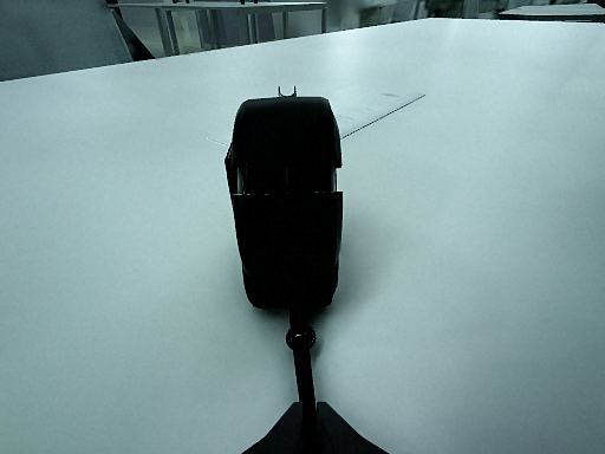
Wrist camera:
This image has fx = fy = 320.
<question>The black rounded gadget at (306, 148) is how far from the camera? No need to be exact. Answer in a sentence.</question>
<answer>It's 0.11m away.</answer>
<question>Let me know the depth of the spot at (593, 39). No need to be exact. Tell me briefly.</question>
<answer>Estimated at 0.93m.</answer>
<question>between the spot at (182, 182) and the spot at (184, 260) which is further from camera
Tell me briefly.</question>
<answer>Farther: the spot at (182, 182)</answer>
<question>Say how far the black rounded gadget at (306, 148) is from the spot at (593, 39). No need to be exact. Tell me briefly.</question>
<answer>1.28m</answer>
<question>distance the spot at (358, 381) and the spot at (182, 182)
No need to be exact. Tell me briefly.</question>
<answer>roughly 0.20m</answer>
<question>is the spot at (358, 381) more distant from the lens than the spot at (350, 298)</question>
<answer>No</answer>
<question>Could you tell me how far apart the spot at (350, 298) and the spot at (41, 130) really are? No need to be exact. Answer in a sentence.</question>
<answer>My estimate is 0.39m.</answer>
